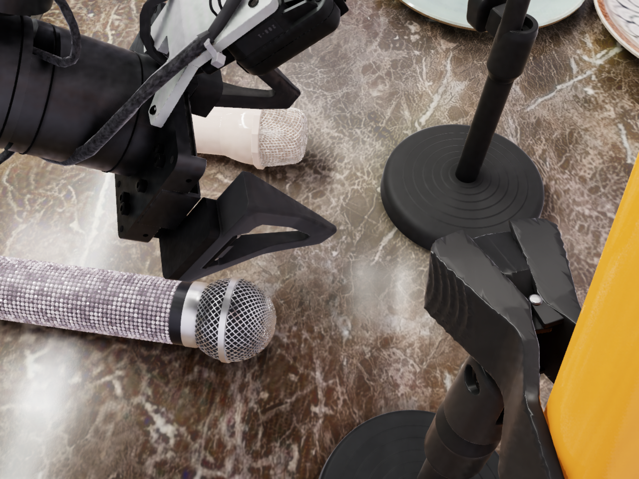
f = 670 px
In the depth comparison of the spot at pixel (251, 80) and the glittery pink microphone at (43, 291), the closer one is the glittery pink microphone at (43, 291).
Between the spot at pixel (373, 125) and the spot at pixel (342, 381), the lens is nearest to the spot at pixel (342, 381).
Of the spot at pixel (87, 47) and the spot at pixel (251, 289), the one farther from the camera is the spot at pixel (251, 289).
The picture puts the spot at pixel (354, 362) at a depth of 409 millimetres.
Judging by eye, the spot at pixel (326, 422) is 387 millimetres from the camera.
